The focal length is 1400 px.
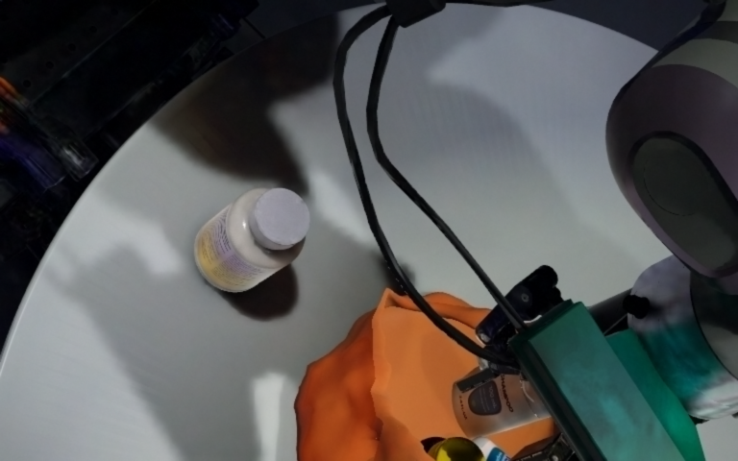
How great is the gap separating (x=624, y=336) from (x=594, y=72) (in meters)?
0.544

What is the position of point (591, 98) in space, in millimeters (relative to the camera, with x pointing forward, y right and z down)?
(1191, 190, -113)

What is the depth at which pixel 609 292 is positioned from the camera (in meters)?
1.141

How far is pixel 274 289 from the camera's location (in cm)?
100.3

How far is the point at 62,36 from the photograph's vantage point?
111.1cm

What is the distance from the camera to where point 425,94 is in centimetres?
111.3

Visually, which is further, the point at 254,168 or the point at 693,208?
the point at 254,168

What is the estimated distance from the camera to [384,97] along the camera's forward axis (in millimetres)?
1094

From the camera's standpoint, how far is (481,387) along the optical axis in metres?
1.004

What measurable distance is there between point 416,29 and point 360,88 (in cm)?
8.0

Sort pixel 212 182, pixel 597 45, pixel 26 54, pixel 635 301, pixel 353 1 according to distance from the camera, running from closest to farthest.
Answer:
pixel 635 301, pixel 212 182, pixel 26 54, pixel 597 45, pixel 353 1

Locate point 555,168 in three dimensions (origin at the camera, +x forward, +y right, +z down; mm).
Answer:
(1152, 154, -51)

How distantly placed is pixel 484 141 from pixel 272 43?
19.2cm

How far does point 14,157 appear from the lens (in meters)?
1.030

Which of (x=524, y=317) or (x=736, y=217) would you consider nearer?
(x=736, y=217)

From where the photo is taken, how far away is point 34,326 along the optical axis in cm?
91.6

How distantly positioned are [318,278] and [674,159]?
1.461 ft
